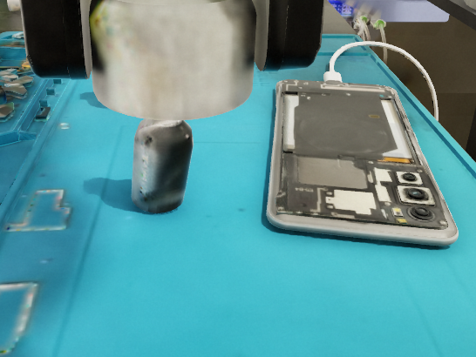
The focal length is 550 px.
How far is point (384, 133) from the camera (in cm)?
28.5
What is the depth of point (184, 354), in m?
0.167
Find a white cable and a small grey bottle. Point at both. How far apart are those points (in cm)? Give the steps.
White cable: at (425, 75), depth ~ 43.3 cm
Small grey bottle: at (171, 144), depth ~ 21.7 cm
Difference in the image plane ~ 19.7 cm
Depth difference = 43.3 - 21.7 = 21.6 cm
Distance = sqrt(difference in the image plane**2 + depth difference**2) = sqrt(19.7**2 + 21.6**2) = 29.2 cm
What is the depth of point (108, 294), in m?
0.190
